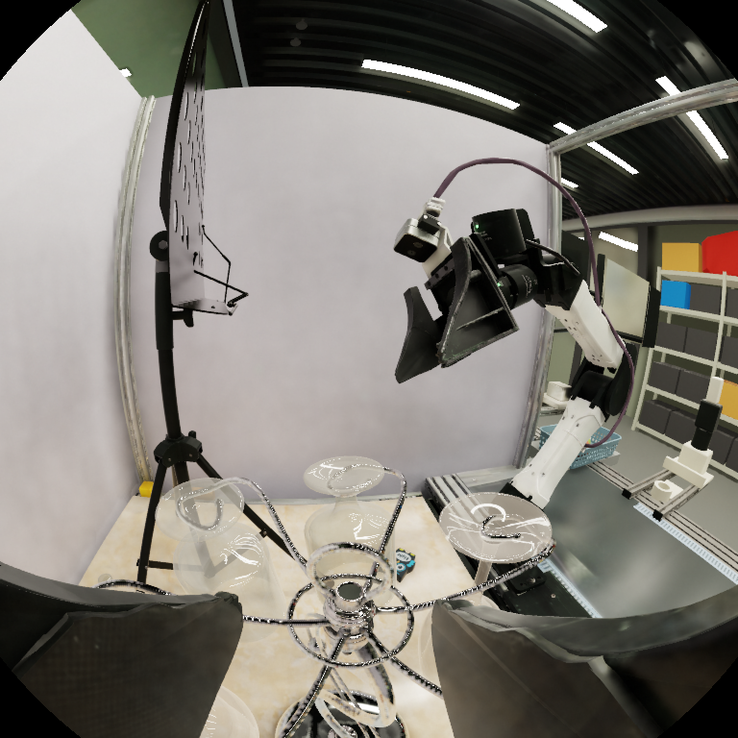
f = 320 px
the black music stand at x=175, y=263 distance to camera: 175 mm
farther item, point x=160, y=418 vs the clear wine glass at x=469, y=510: Point x=160, y=418
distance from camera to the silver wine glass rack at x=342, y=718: 209 mm
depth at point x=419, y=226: 323 mm
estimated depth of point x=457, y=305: 267 mm
